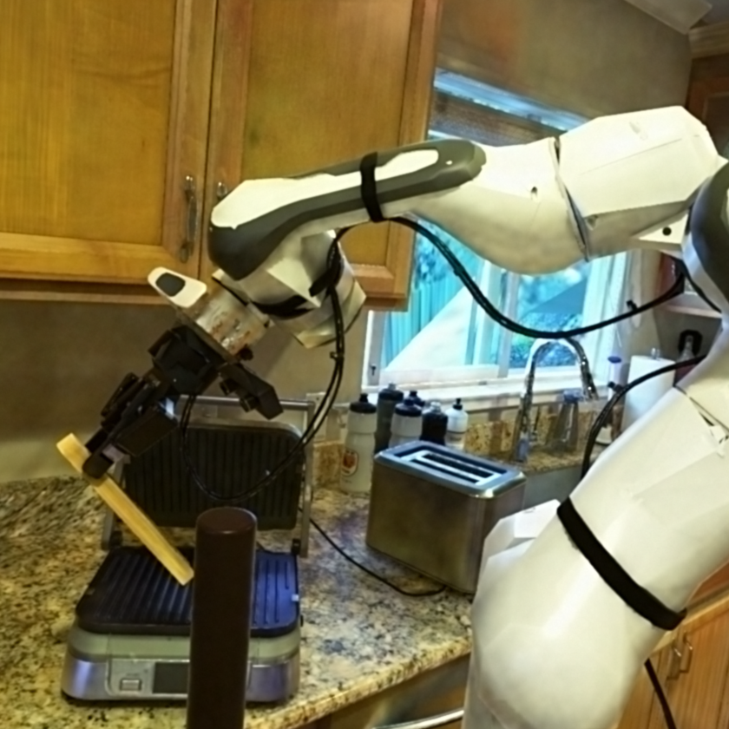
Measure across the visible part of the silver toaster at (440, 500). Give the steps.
Actual size ≈ 24.3 cm
Endpoints: (409, 567), (462, 453)
Size in the image = √((462 - 409)² + (567 - 453)²) = 126 px
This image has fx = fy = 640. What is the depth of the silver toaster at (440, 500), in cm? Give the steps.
Depth = focal length × actual size / size in the image = 640 × 24.3 / 126 = 123.4 cm
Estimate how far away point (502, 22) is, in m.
1.72
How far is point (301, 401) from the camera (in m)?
1.19
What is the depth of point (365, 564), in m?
1.20
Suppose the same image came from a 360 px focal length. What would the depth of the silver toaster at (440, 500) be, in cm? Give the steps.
Depth = focal length × actual size / size in the image = 360 × 24.3 / 126 = 69.4 cm
